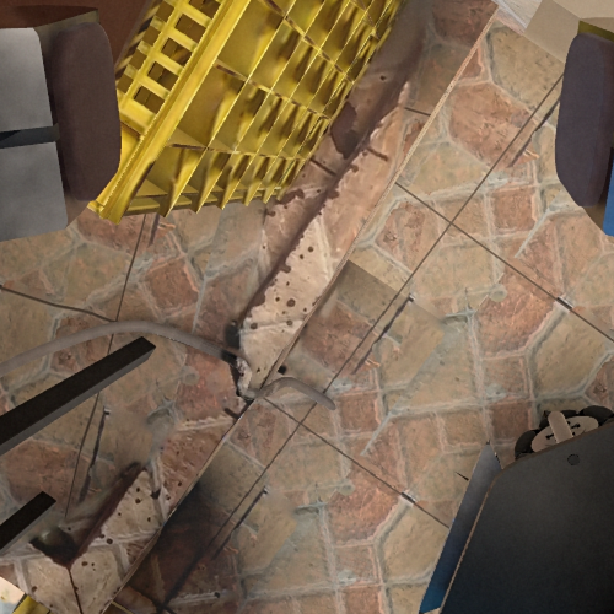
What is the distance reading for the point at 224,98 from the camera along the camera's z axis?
18.77 inches

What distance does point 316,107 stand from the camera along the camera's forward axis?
2.406ft

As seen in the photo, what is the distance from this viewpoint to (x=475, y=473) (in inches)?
34.75

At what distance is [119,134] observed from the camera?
141 millimetres

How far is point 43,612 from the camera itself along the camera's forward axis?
1.071 m

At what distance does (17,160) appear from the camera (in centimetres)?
10.9

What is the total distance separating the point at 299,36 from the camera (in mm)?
517

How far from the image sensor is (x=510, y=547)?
767 mm

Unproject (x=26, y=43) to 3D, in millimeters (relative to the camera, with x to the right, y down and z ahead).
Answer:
(-42, -40, 103)

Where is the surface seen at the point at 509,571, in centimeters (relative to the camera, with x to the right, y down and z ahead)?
(22.9, 29.1, 77.3)

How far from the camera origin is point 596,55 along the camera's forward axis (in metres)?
0.109

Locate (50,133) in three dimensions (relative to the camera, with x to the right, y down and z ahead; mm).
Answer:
(-43, -30, 116)

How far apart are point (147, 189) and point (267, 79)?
0.137 metres
